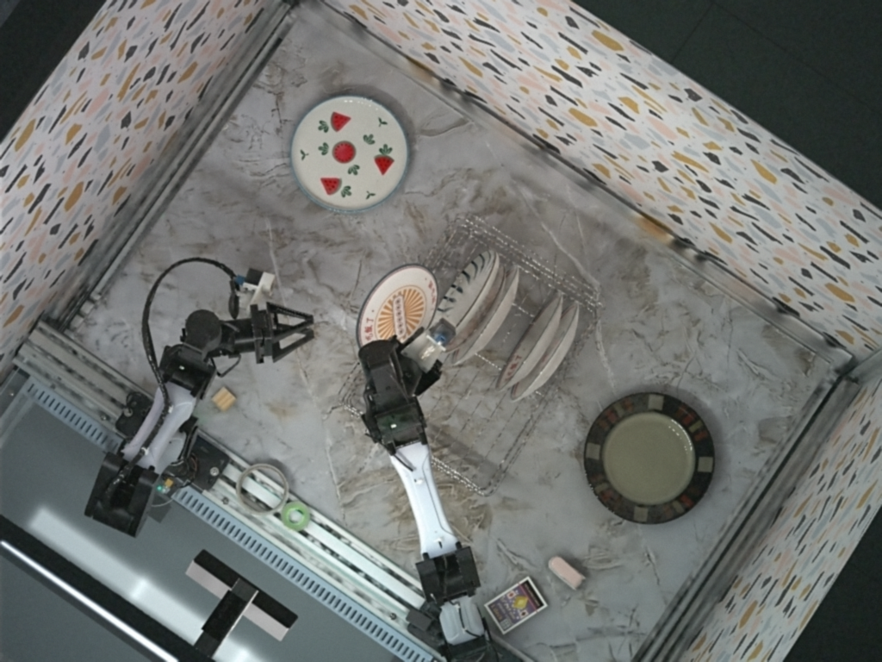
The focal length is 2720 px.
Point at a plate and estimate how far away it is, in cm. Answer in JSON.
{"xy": [652, 461], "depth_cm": 467.1}
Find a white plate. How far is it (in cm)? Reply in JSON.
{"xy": [524, 356], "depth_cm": 465.3}
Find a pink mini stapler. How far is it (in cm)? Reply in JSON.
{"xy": [574, 582], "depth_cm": 461.5}
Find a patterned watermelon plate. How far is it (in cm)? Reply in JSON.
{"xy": [356, 170], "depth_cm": 472.6}
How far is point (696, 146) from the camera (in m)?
4.157
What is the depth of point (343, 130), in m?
4.735
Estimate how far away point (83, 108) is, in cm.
414.8
